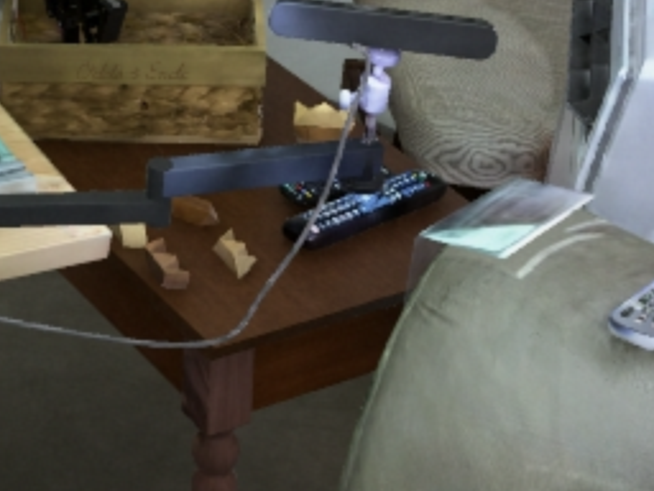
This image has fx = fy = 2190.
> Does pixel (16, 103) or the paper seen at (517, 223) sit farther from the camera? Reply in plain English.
Given pixel (16, 103) and the paper seen at (517, 223), the farther one from the lens is pixel (16, 103).
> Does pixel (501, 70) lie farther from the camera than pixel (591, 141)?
Yep.
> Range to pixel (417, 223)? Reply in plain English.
In camera coordinates, pixel (417, 223) has a depth of 7.7 feet.
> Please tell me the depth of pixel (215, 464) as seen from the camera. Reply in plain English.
The estimated depth of pixel (215, 464) from the camera is 7.2 feet.
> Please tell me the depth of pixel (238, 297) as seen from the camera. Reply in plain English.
From the viewpoint of this photo, pixel (238, 297) is 7.2 feet away.
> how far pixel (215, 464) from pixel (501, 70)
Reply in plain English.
The straight-line distance between pixel (215, 464) and pixel (501, 70) is 2.9 feet.
